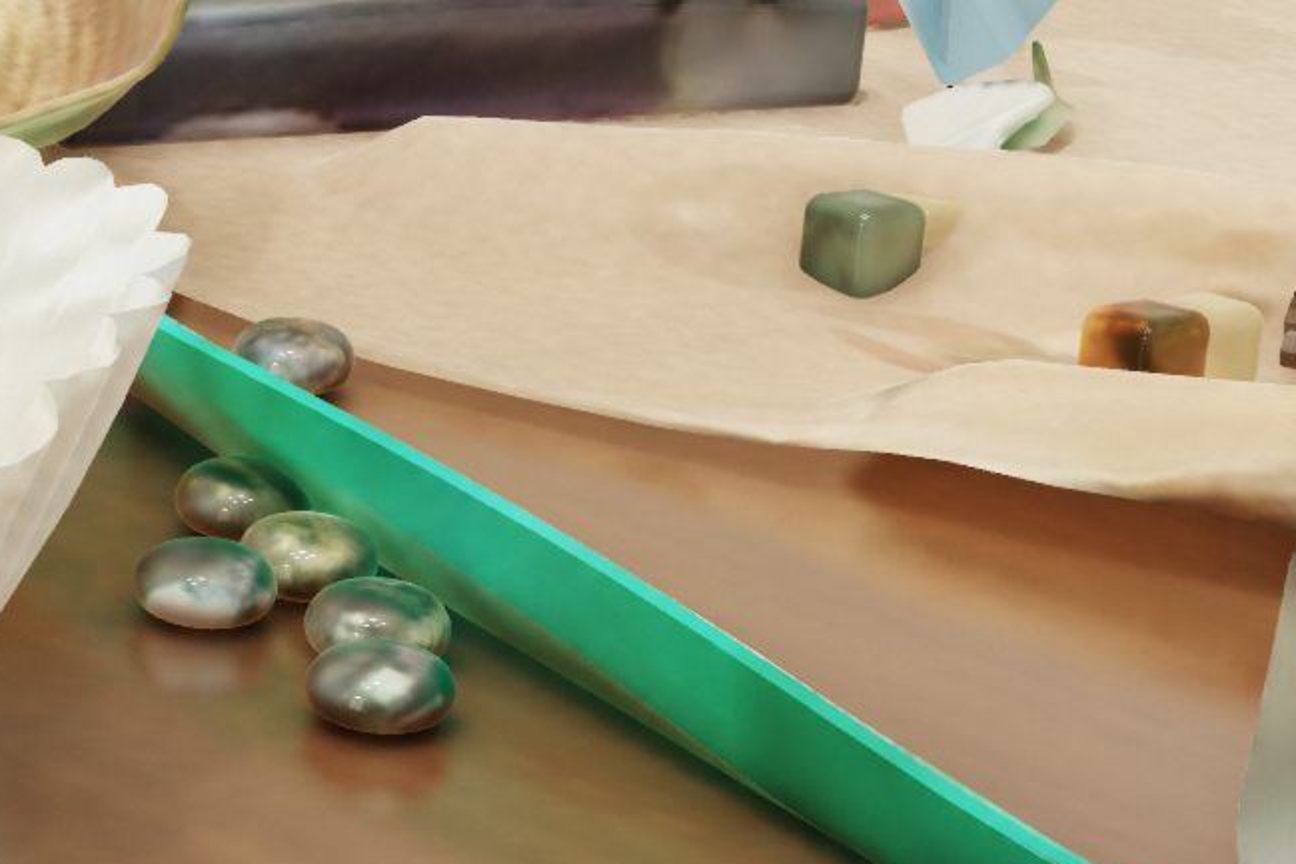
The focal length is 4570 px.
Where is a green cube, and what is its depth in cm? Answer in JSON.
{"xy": [849, 234], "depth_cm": 66.3}
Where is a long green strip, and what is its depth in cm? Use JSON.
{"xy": [614, 609], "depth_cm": 49.7}
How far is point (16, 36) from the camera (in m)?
0.659
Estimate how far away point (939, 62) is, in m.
0.736
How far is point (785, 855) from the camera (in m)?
0.482
